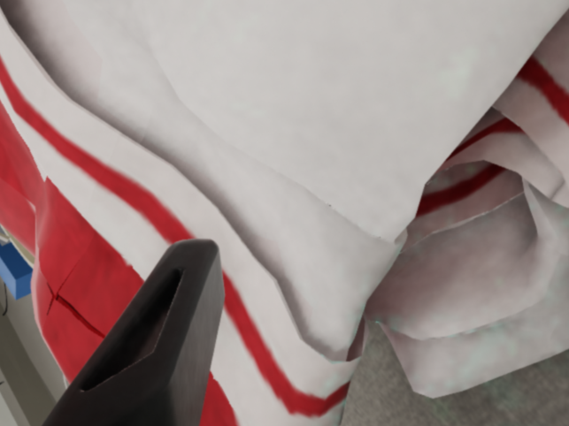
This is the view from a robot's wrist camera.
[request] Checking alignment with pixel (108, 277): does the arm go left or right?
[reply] left
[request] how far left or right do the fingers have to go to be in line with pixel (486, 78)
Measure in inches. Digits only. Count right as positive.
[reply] +0.3
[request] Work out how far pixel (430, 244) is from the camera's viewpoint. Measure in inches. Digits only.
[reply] 5.8
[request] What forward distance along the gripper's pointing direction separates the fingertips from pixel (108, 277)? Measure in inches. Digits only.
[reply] 1.2
